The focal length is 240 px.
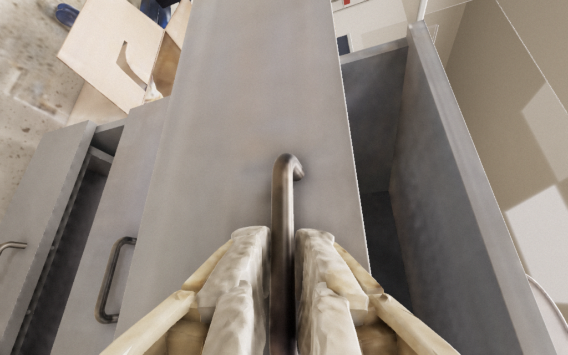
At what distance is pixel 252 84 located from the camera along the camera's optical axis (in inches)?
7.17

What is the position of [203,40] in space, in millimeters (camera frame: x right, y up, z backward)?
(-76, 129, -228)

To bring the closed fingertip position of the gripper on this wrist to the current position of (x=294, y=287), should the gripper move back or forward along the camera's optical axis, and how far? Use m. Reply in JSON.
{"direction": "back", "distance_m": 0.020}

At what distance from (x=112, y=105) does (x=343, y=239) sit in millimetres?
724

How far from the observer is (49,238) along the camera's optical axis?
413 mm

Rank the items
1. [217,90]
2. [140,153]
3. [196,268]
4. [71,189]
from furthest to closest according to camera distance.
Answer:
[71,189] > [140,153] > [217,90] > [196,268]

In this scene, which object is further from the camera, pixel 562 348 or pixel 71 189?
pixel 71 189

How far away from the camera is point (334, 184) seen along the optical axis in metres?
0.13

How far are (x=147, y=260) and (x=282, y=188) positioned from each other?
107 mm

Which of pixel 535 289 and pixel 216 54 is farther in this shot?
pixel 535 289

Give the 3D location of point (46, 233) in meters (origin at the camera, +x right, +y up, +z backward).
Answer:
(-0.404, -0.095, -0.409)

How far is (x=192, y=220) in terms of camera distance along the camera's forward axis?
0.498ft

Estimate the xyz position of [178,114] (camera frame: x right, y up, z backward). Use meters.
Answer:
(-0.087, 0.052, -0.198)

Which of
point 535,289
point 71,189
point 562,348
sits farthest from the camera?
point 71,189

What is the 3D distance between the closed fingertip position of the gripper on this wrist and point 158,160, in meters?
0.13

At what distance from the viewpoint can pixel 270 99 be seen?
170 mm

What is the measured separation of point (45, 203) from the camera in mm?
438

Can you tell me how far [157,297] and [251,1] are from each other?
0.836 feet

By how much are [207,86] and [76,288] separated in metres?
0.36

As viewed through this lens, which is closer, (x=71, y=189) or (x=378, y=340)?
(x=378, y=340)

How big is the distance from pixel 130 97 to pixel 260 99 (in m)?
0.52

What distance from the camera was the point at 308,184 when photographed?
0.443ft

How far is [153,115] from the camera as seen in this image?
0.44m

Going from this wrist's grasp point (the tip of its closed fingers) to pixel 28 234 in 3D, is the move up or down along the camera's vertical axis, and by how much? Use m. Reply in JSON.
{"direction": "down", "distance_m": 0.070}

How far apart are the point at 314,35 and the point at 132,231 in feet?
1.12

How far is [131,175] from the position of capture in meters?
0.40

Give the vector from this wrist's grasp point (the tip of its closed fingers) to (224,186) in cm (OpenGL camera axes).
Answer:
(-3.7, 2.4, -4.1)
